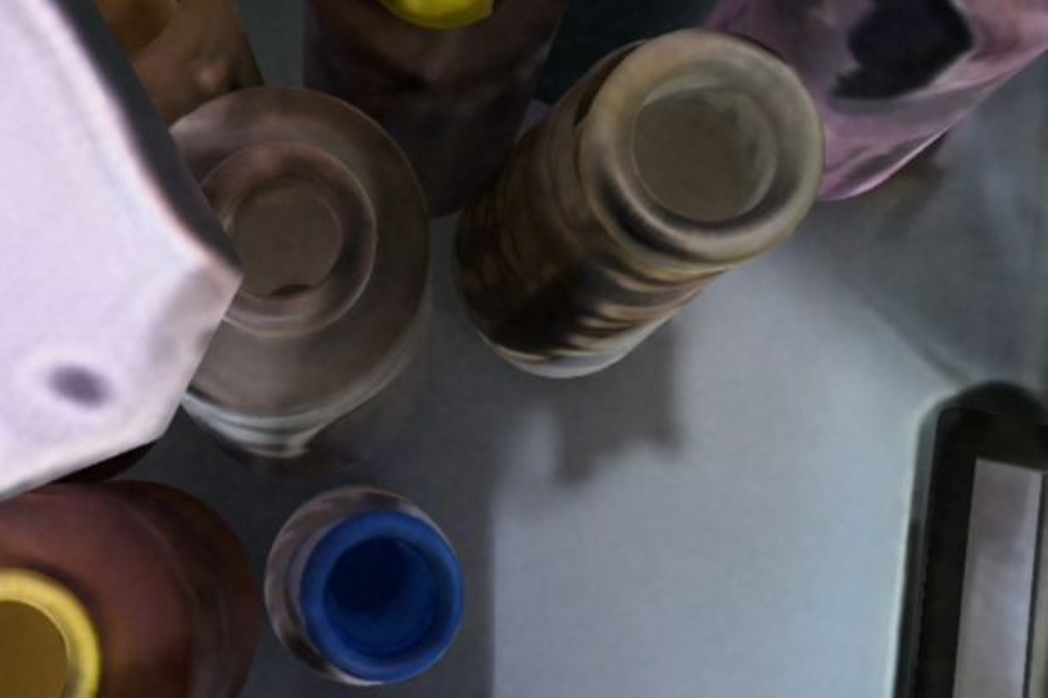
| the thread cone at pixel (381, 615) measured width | 0.026 m |
